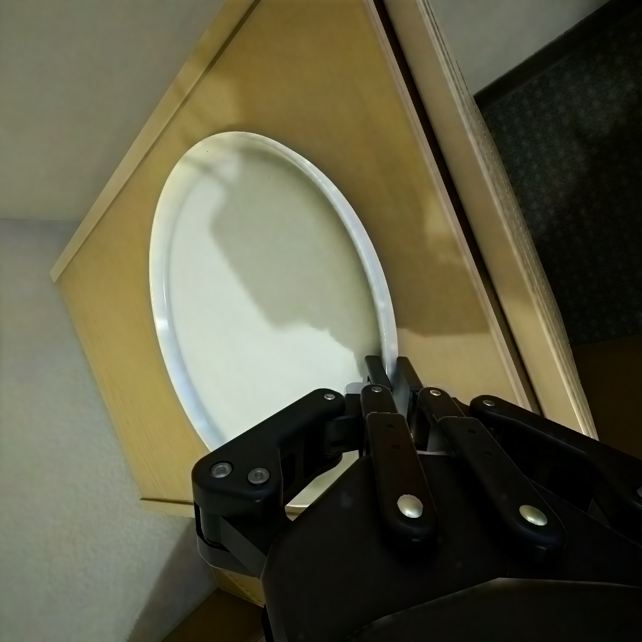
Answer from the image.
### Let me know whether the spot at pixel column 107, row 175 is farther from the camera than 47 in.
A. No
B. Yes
A.

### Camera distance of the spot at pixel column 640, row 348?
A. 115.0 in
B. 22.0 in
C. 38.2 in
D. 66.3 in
B.

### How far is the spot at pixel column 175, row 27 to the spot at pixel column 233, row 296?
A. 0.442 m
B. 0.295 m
B.

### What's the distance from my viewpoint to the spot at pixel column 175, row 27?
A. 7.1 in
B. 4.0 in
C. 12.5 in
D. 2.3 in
C.

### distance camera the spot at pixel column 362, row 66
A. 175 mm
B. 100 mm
A.

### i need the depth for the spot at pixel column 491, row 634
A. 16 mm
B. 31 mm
B.

